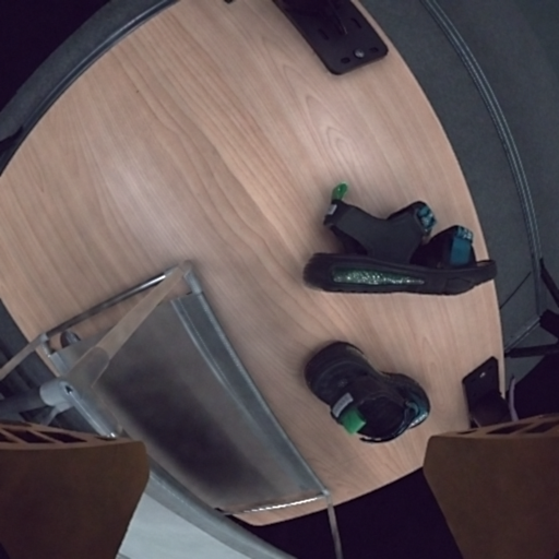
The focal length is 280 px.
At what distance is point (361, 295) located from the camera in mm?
281

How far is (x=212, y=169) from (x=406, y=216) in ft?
0.569

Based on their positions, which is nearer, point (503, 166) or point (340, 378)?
point (340, 378)

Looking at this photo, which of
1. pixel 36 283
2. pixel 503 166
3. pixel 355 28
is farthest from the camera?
pixel 503 166

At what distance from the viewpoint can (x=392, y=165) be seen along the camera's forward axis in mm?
240

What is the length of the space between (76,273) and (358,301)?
1.043 feet

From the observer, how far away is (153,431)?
1.091ft

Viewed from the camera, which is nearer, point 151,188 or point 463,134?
point 151,188

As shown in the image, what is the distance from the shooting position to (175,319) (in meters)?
0.276

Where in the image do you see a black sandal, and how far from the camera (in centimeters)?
(383, 418), 31.3 centimeters

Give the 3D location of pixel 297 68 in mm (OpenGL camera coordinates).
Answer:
(17, 198, -207)

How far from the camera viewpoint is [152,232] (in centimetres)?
25.0

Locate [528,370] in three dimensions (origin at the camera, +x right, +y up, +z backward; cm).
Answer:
(157.4, -57.5, -117.7)

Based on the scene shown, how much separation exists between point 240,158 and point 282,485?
1.619 feet

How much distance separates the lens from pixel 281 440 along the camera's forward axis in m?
0.336

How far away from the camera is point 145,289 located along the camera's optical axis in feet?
0.851

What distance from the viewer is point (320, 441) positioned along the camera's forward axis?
1.159 feet

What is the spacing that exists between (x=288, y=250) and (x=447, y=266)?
0.477 feet
